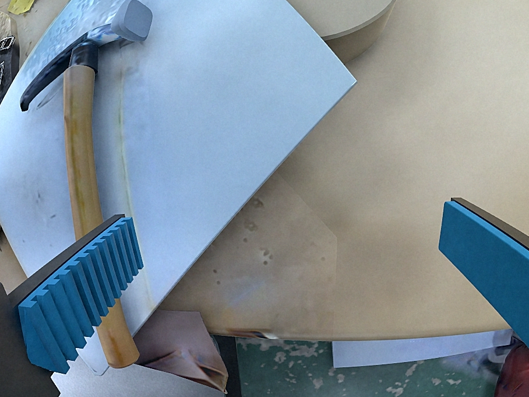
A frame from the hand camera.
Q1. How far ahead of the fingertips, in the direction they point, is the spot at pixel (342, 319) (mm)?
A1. roughly 102mm

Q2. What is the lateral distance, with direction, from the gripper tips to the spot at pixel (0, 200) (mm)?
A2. left by 271mm

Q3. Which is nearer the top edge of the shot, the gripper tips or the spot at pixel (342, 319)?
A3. the gripper tips

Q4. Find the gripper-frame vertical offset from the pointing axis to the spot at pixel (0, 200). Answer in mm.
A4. down by 18mm

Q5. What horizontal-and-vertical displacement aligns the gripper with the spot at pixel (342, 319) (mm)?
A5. right by 41mm; down by 111mm

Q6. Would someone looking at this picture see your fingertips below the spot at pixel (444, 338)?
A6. no

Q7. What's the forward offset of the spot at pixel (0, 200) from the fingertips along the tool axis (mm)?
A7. roughly 128mm

